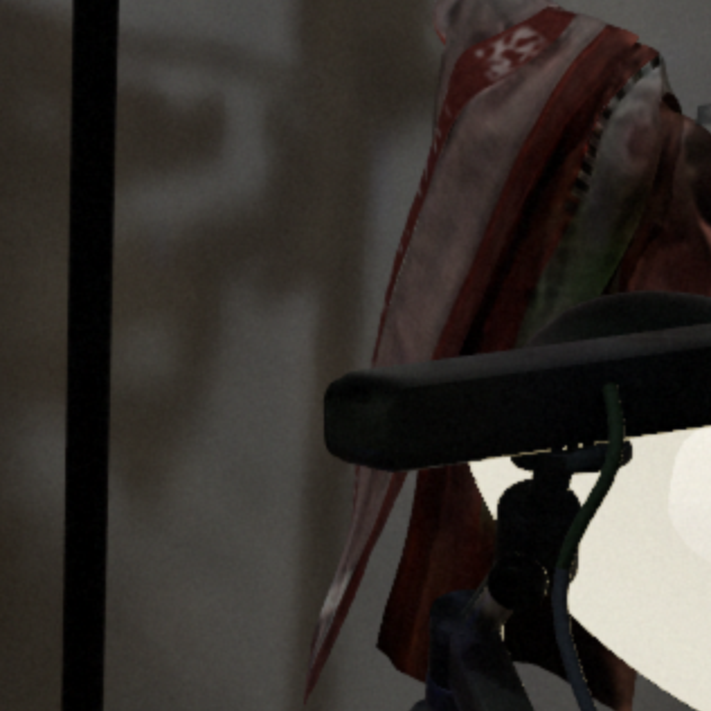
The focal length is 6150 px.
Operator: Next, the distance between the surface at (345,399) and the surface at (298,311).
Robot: 2.8ft
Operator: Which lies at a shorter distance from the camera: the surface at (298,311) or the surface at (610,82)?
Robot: the surface at (610,82)
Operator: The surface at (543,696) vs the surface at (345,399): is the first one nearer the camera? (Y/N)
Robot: N
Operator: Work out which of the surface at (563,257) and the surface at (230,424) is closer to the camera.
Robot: the surface at (563,257)
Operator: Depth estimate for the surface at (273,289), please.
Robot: 9.2ft
